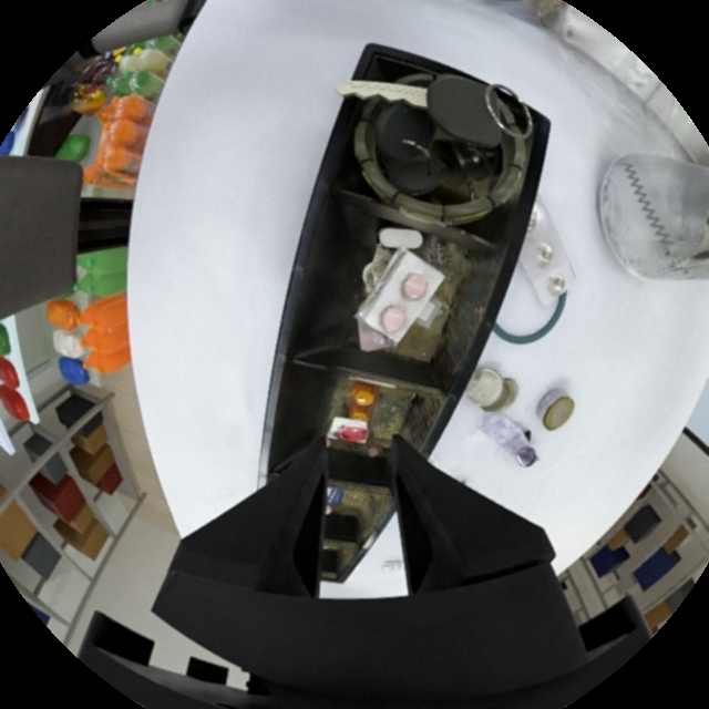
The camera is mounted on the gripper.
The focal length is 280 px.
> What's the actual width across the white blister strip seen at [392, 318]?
1.0 inches
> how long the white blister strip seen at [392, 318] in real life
1.6 inches
